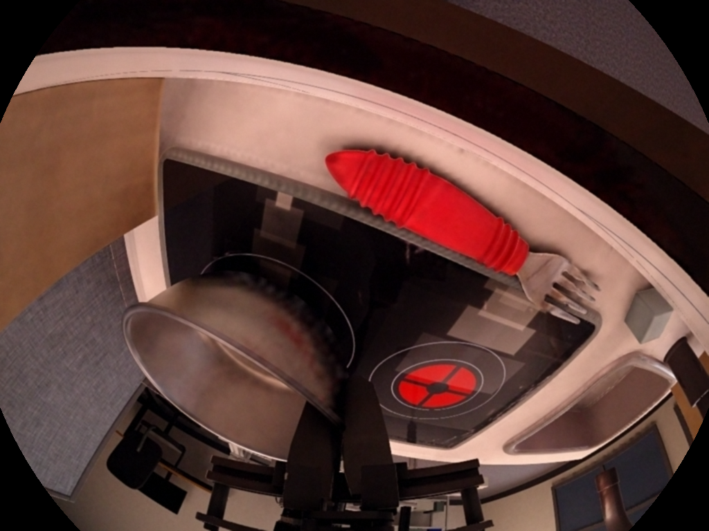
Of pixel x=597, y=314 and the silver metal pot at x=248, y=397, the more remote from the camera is the silver metal pot at x=248, y=397.
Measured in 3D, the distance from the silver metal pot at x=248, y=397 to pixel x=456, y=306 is 0.141 metres.
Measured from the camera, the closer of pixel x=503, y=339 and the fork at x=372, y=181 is the fork at x=372, y=181.
